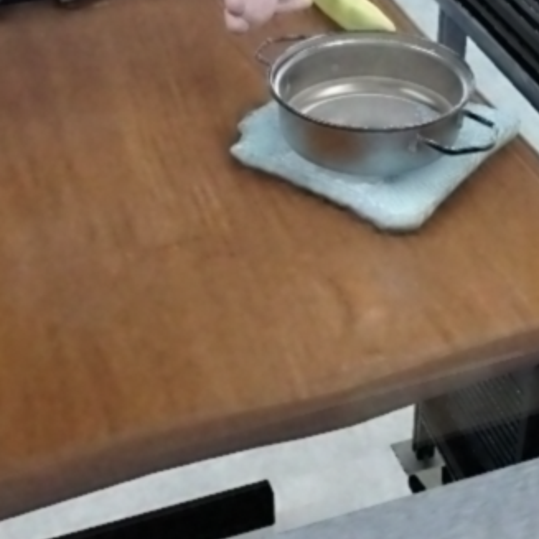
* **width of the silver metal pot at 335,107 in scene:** 92 mm
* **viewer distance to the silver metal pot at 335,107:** 602 mm
